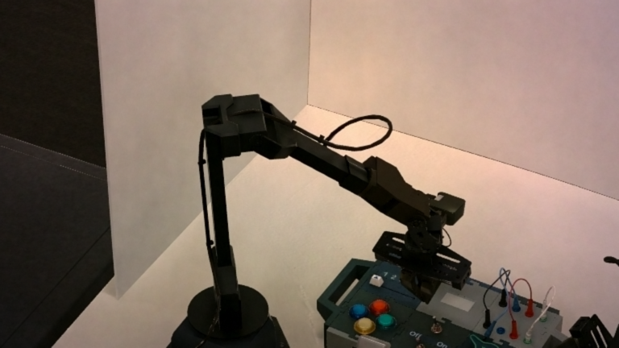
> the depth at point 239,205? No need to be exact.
3.3 metres
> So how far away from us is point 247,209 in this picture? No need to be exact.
3.3 metres
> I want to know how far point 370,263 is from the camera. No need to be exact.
3.0 metres
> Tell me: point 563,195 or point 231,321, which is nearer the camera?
point 231,321
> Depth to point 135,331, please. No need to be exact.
3.0 metres
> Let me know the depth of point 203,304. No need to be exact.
2.8 metres
